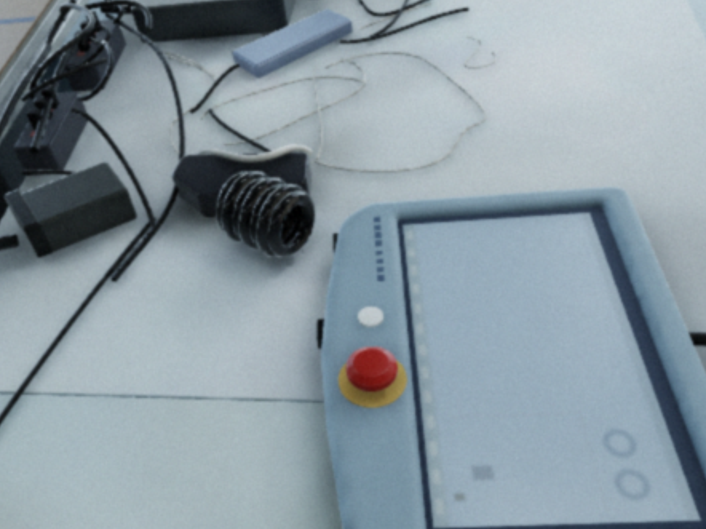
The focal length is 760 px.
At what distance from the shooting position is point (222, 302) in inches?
23.05

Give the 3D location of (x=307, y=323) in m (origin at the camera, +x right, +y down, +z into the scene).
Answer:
(-0.034, 0.044, 0.562)

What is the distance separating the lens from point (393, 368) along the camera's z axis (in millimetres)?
463

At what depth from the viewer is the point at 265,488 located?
0.466 meters

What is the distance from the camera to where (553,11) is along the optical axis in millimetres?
850

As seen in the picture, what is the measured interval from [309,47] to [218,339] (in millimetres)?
407

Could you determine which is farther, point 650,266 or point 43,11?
point 43,11

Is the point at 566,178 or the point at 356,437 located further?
the point at 566,178

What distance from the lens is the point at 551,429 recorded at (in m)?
0.450

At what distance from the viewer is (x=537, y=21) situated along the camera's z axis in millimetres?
840

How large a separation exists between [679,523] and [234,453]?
263mm

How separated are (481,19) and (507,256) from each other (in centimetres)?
39.9

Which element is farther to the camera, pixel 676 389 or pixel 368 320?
pixel 368 320

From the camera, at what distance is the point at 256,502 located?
0.460 metres

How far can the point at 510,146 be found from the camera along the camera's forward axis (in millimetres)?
689

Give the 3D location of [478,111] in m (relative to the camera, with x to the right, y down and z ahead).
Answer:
(0.118, -0.144, 0.733)

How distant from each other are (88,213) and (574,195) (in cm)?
39.7
